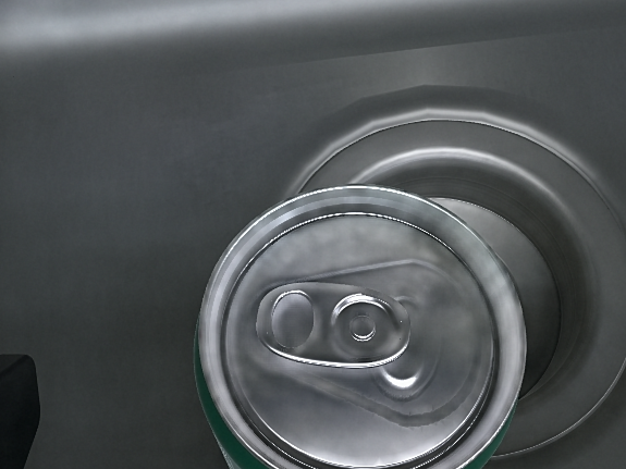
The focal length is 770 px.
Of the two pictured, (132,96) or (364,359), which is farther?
(132,96)

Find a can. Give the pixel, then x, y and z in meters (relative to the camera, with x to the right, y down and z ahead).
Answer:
(368,326), at (0.009, 0.015, 0.126)

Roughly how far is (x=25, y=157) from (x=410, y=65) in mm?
134

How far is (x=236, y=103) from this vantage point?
0.866ft

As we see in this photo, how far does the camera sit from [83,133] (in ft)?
0.848

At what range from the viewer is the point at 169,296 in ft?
0.778

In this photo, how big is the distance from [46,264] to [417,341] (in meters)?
0.150

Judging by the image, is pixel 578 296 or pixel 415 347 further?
pixel 578 296

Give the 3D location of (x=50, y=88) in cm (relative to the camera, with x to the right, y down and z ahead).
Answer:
(-9.0, -5.0, 26.4)

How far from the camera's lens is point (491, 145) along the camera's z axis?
26.3 centimetres

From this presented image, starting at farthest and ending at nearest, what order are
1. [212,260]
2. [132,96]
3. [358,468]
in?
[132,96], [212,260], [358,468]

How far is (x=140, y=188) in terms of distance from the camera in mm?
251

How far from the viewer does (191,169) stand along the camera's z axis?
10.05 inches

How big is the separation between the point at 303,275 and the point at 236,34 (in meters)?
0.161

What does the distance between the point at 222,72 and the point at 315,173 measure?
0.049m

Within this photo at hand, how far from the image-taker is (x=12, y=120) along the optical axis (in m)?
0.258

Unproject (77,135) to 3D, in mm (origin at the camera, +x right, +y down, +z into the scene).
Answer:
(-79, -33, 258)

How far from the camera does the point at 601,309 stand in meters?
0.240
